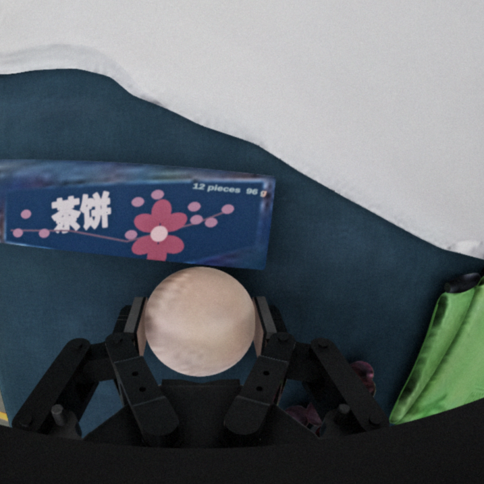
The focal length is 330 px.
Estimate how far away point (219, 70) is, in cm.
17.9
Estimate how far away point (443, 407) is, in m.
0.202
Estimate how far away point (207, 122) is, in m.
0.187
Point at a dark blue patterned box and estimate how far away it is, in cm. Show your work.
Position in the image: (159, 225)
Opposite edges: (124, 257), (133, 163)
Apparent span = sqrt((133 - 124)^2 + (257 - 163)^2) = 94 px
Actual span ≈ 4.8 cm
Depth = focal length * actual span / apparent span = 330 * 4.8 / 94 = 16.9 cm
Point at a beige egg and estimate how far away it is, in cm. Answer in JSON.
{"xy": [215, 319], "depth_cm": 15.8}
